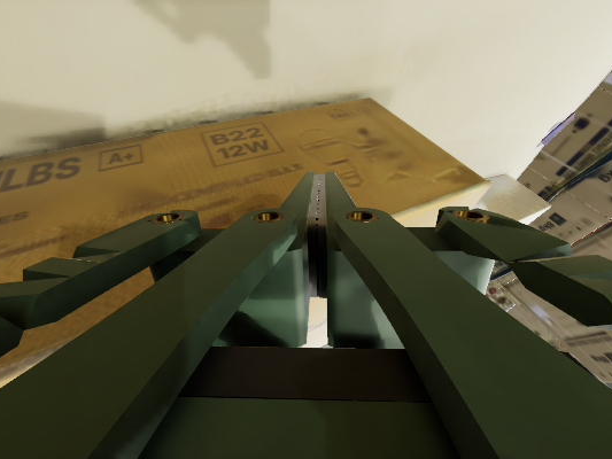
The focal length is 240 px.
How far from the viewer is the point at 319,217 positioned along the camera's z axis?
0.062 metres

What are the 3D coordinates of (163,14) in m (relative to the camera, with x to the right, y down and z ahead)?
(-0.095, -0.145, 0.166)

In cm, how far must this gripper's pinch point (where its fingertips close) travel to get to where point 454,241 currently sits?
8.4

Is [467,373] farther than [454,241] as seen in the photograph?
No

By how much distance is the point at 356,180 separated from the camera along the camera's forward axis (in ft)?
0.590

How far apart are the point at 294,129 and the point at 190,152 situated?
0.091 meters

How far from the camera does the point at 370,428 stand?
0.69 inches

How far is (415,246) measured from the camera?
0.034 m

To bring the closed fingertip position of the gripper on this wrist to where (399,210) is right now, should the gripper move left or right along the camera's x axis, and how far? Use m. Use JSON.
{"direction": "right", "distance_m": 0.056}

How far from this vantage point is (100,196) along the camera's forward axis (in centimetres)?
15.8

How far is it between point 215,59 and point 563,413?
0.823 feet

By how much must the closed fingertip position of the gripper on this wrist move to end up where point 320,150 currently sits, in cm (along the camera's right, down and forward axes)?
(0.5, -4.9, 8.0)

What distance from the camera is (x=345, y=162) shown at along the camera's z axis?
193 mm

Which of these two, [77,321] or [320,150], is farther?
[320,150]

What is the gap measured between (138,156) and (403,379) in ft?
0.730

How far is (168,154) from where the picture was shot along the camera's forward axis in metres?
0.189

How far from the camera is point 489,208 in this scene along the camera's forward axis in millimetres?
541

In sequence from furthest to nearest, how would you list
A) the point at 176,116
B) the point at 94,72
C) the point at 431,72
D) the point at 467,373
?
the point at 431,72 → the point at 176,116 → the point at 94,72 → the point at 467,373

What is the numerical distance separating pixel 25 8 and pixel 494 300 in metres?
1.168

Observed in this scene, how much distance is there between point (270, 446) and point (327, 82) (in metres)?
0.290

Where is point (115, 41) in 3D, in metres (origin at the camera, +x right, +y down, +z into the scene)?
(-0.127, -0.126, 0.167)

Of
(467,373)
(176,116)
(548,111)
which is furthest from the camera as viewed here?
(548,111)

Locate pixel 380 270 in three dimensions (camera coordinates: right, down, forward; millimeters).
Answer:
(9, 5, 28)

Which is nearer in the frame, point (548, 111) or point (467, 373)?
point (467, 373)

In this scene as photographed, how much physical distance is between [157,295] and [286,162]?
0.570 ft

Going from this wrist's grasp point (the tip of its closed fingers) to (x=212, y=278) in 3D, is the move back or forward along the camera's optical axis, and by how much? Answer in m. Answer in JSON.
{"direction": "back", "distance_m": 0.093}

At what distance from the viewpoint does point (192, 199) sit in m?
0.160
